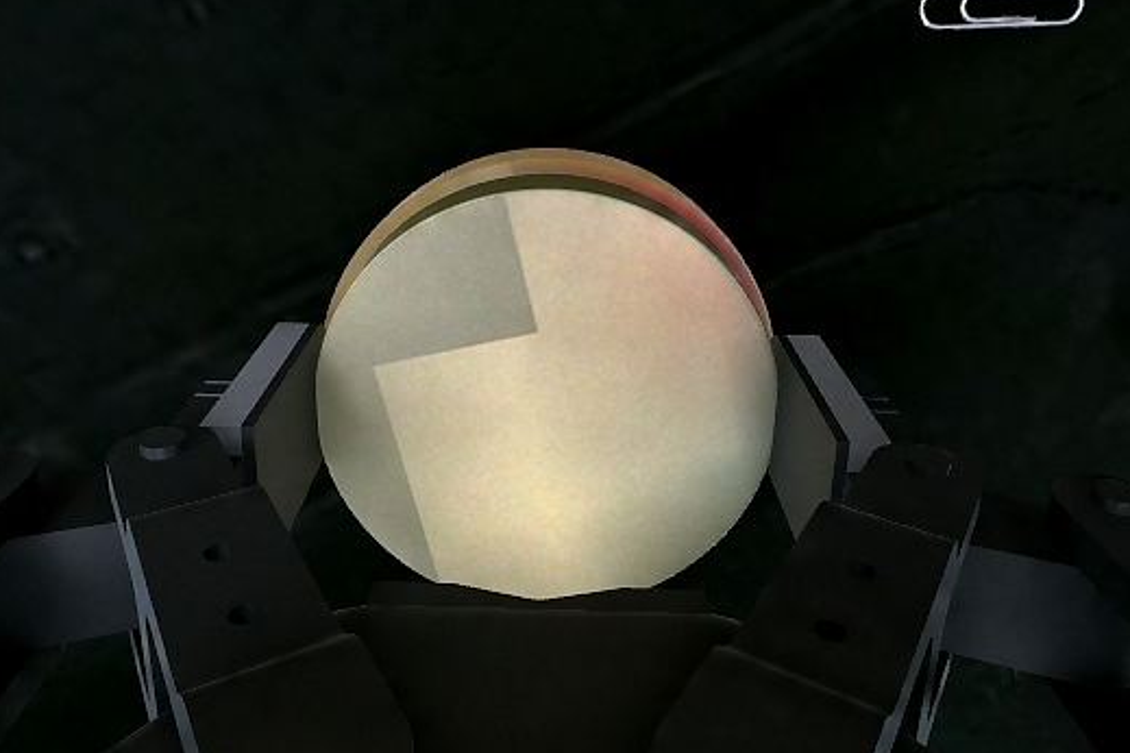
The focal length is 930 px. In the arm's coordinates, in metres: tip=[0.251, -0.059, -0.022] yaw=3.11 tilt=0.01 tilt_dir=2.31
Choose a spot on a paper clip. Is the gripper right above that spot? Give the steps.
Paper clip: at (1028, 18)
Where the gripper would land: (547, 344)
Error right in the image ≈ 0.082 m
Error up in the image ≈ 0.057 m
Image right, in the arm's axes = (cos(yaw), sin(yaw)) = (cos(3.11), sin(3.11)) = (-1.000, 0.032)
Image up, in the arm's axes = (-sin(yaw), cos(yaw)) = (-0.032, -1.000)
Move = error right · image right + error up · image up = 0.082 · (-1.000, 0.032) + 0.057 · (-0.032, -1.000) = (-0.084, -0.054) m
Target = tip + move = (0.251, -0.059) + (-0.084, -0.054) = (0.167, -0.113) m
Length of the move = √((-0.084)² + (-0.054)²) = 0.100 m
Lined up (within 0.02 m)? 0.100 ≥ 0.02, so no
